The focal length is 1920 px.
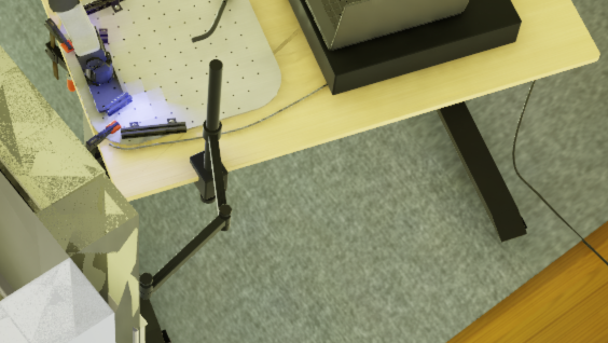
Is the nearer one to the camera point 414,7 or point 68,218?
point 68,218

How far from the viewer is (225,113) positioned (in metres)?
4.452

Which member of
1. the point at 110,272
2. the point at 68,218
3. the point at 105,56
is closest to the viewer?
the point at 68,218

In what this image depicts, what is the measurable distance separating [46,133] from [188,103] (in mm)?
1869

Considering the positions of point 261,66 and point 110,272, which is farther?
point 261,66

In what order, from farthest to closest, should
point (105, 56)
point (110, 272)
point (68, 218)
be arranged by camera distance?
point (105, 56), point (110, 272), point (68, 218)

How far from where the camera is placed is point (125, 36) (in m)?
4.542

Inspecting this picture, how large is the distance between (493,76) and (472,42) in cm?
9.7

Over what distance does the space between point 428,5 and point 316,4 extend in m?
0.276

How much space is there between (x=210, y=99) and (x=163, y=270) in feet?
1.268

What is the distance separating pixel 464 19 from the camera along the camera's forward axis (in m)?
4.535

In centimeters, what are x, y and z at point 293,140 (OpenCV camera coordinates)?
(-2.4, -7.1, 443.5)

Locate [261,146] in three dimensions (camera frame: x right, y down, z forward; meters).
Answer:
(-0.098, -0.058, 4.421)

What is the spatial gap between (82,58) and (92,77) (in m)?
0.105

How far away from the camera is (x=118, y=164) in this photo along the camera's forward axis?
14.334ft

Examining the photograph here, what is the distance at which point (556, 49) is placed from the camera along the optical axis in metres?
4.620

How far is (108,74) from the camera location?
14.525 ft

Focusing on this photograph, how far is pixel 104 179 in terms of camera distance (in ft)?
8.412

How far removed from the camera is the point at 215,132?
4.203m

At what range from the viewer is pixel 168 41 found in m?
4.543

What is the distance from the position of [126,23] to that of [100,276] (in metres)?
1.827

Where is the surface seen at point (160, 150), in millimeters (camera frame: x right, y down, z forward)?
(-330, -48, 4396)

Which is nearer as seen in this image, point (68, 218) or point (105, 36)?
point (68, 218)
